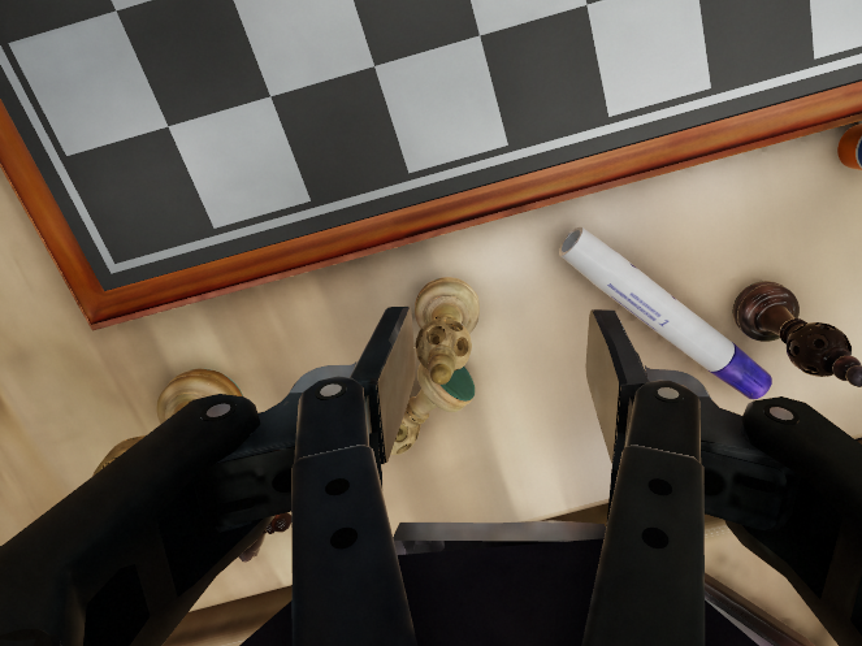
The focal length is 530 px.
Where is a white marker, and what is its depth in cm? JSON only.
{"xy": [705, 335], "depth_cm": 23.5}
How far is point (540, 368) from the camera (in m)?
0.256
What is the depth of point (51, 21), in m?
0.182
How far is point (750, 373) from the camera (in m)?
0.242
